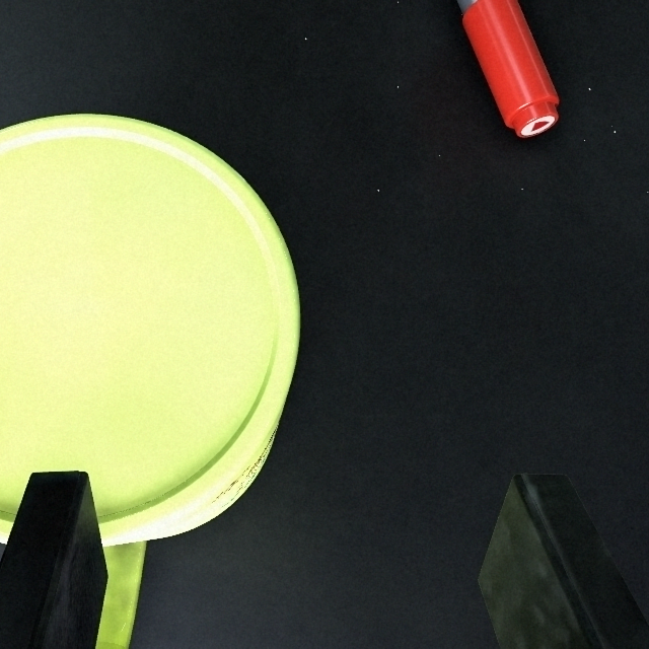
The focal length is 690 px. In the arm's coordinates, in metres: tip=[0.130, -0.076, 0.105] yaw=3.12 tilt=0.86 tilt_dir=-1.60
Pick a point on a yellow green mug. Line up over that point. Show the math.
Yellow green mug: at (17, 255)
Where the gripper would land: (264, 509)
Gap right in the image ≈ -0.050 m
Gap up in the image ≈ 0.046 m
Image right, in the arm's axes = (cos(yaw), sin(yaw)) = (cos(3.12), sin(3.12)) = (-1.000, 0.022)
Image up, in the arm's axes = (-sin(yaw), cos(yaw)) = (-0.022, -1.000)
Move = gap right × image right + gap up × image up = -0.050 × (-1.000, 0.022) + 0.046 × (-0.022, -1.000) = (0.049, -0.047) m
New position = tip + move = (0.130, -0.076) + (0.049, -0.047) = (0.179, -0.123) m
Distance to move = √(0.049² + (-0.047)²) = 0.068 m
Lined up before moving (within 0.02 m)? 0.068 ≥ 0.02, so no
